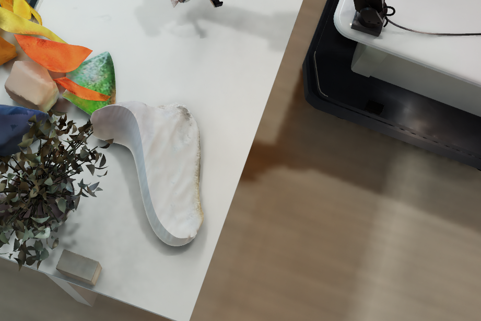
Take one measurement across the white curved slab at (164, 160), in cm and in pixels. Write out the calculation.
Physical size ≈ 28.9 cm
Edge pixels: (127, 101), (203, 220)
Size in the image = √((203 - 127)² + (220 - 101)²) = 141 px
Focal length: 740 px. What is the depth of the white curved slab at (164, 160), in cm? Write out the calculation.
Distance = focal length · physical size / size in the image = 740 · 28.9 / 141 = 151.7 cm
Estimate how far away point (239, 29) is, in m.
1.69
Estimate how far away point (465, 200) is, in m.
2.39
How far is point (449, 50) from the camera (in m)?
1.71
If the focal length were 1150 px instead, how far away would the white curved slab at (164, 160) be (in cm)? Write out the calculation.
Distance = focal length · physical size / size in the image = 1150 · 28.9 / 141 = 235.7 cm
